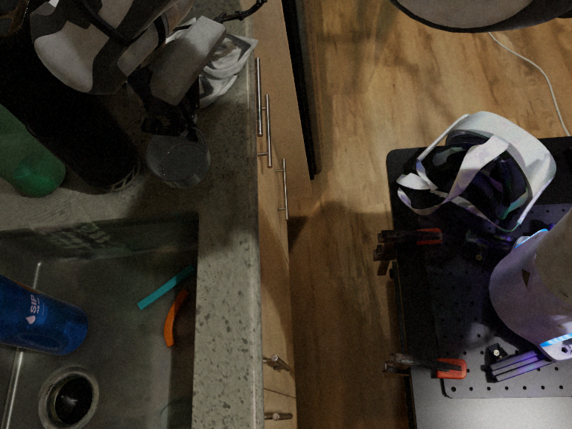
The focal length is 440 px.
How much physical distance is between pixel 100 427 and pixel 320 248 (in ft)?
3.240

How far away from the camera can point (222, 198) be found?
0.721m

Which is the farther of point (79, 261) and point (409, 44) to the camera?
point (409, 44)

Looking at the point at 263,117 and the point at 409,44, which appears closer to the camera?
the point at 263,117

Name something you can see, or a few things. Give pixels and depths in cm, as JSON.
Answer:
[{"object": "teal strip", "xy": [182, 274], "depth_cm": 83.2}, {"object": "appliance door", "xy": [308, 11], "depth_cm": 105.0}, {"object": "black cylindrical container", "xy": [100, 157], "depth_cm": 64.7}, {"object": "drawer", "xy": [282, 202], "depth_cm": 144.8}, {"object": "white vr headset", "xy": [488, 157], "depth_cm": 69.9}, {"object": "blue water bottle", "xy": [37, 324], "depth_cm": 68.2}]

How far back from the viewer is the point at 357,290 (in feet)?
4.967

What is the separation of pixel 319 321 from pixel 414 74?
3.658ft

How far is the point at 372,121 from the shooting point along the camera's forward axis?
179.1 centimetres

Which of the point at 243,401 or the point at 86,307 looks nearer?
the point at 243,401

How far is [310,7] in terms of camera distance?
1077 mm

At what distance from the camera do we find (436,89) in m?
1.816

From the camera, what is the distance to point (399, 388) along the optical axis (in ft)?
4.498

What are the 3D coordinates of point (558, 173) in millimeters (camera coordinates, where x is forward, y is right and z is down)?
(787, 491, -73)

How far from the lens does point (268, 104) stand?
41.24 inches

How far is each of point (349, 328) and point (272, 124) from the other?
28.38 inches

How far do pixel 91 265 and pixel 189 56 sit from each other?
1.667ft

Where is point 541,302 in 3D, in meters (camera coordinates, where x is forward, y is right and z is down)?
(0.557, 0.324, 0.111)

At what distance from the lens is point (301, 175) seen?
1.532 m
